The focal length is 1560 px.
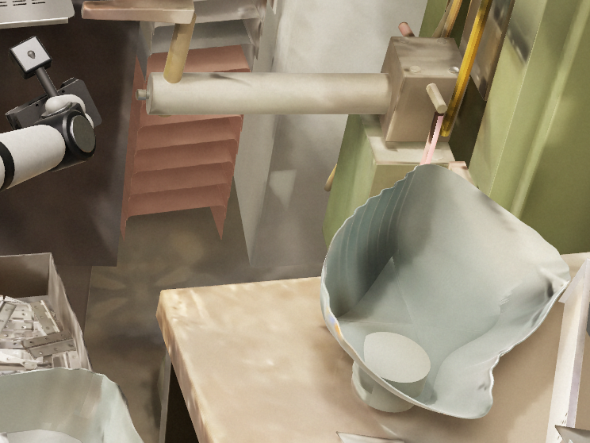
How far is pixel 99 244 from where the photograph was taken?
110.18 inches

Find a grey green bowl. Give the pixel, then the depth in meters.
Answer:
[443,321], 2.018 meters

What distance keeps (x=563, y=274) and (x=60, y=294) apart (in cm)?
68.0

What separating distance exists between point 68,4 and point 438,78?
562 mm

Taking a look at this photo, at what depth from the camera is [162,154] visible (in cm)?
316.3

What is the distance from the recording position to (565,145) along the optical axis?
218.5 centimetres

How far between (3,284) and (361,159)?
1.916ft

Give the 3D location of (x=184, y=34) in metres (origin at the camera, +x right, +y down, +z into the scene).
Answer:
(-0.156, -0.263, 2.194)

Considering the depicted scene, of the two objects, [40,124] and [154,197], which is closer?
[40,124]

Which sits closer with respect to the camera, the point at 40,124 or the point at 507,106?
the point at 40,124

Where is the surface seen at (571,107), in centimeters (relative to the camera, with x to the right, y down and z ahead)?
(37.9, -15.6, 214.0)

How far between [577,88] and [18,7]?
82.7 cm

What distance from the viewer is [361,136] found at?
239.4 centimetres

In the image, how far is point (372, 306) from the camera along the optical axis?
1994 mm

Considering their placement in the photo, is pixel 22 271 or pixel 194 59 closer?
pixel 22 271

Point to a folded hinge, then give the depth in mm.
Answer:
(49, 321), 2121 mm

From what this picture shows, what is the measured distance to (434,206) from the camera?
2115mm

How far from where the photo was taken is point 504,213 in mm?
2131

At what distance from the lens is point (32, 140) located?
1775 millimetres
